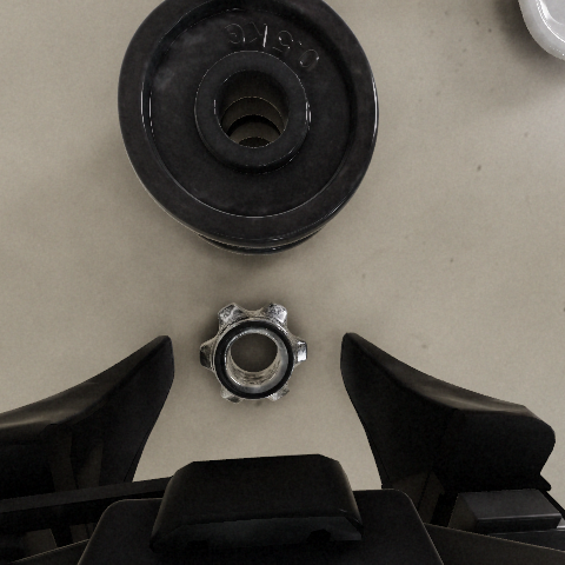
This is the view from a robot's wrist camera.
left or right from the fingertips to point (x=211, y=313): Left
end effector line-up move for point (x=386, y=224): Right by 7 cm, up by 6 cm
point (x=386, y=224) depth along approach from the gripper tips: 3 cm
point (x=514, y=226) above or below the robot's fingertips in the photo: Above
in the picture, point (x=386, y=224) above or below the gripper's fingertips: Above
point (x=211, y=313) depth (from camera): 14 cm
